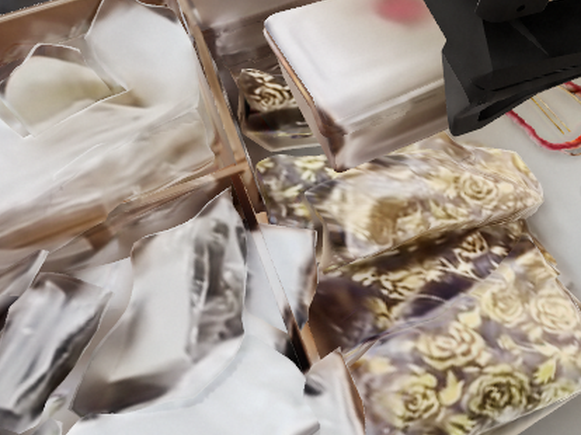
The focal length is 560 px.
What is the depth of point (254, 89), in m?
0.39
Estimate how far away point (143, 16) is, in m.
0.41
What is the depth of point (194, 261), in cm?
28.9
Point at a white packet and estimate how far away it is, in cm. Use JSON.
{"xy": [173, 330], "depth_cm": 26.6}
